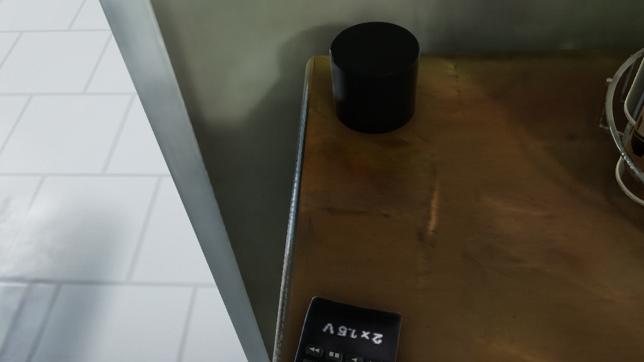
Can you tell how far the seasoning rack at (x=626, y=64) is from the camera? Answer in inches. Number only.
12.9
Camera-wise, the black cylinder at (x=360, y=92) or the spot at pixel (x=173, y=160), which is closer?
black cylinder at (x=360, y=92)
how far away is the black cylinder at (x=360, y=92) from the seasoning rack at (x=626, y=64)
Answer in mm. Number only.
150
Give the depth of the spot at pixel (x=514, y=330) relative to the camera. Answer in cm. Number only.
28.2
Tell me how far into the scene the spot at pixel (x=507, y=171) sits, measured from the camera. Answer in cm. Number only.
34.7
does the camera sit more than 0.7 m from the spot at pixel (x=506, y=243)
no
